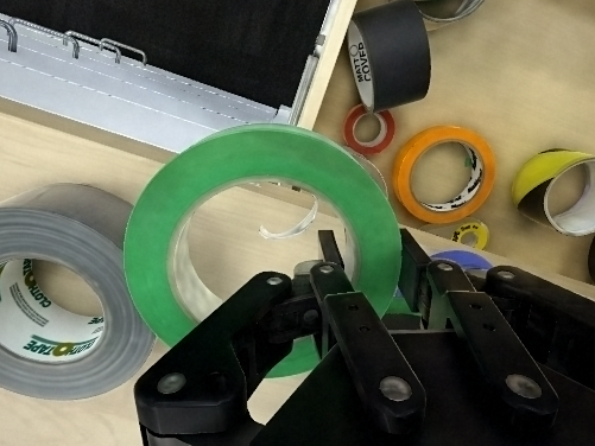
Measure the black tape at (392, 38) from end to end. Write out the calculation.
Actual span ≈ 8.3 cm
Edge pixels: (376, 6), (404, 104)
Span in pixels = sqrt((404 - 376)^2 + (104 - 6)^2) = 102 px
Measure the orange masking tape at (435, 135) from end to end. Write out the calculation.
Actual span ≈ 10.5 cm
Edge pixels: (407, 209), (480, 136)
Span in pixels = sqrt((480 - 407)^2 + (209 - 136)^2) = 103 px
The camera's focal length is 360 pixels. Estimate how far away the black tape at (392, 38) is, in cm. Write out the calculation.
Depth = focal length * actual span / span in pixels = 360 * 8.3 / 102 = 29.3 cm
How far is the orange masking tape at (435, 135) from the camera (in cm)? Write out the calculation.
Depth = focal length * actual span / span in pixels = 360 * 10.5 / 103 = 36.7 cm
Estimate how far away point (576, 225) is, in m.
0.39
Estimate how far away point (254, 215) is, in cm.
25.3
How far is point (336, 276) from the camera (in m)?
0.12
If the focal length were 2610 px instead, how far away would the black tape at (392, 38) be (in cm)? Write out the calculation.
Depth = focal length * actual span / span in pixels = 2610 * 8.3 / 102 = 212.4 cm
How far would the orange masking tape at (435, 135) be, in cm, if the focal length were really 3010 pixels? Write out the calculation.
Depth = focal length * actual span / span in pixels = 3010 * 10.5 / 103 = 306.8 cm
